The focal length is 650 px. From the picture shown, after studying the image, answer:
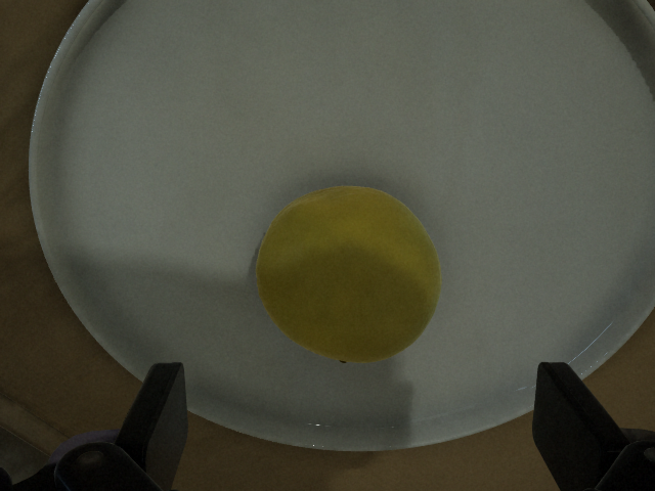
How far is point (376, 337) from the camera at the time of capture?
9.27 inches

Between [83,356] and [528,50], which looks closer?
[528,50]

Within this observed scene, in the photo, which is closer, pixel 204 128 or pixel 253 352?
pixel 204 128

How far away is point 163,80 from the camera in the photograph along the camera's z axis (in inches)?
9.64

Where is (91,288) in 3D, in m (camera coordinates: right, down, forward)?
(-0.109, 0.020, 0.299)

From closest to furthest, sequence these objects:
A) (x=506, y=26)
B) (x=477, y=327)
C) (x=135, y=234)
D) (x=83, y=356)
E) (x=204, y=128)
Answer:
(x=506, y=26) < (x=204, y=128) < (x=135, y=234) < (x=477, y=327) < (x=83, y=356)

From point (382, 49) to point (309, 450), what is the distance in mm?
238

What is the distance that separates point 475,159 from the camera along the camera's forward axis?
0.861 ft

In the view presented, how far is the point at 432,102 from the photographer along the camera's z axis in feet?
0.817

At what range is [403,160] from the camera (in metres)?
0.263

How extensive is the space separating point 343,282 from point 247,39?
95 mm

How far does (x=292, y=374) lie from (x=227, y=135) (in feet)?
0.446

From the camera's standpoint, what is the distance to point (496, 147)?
0.260 meters

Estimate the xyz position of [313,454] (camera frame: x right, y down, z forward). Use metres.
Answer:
(-0.008, 0.122, 0.379)

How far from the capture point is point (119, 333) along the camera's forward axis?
313mm

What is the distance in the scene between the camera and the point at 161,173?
10.53 inches

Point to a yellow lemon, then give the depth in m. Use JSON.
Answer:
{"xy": [383, 282], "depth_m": 0.226}
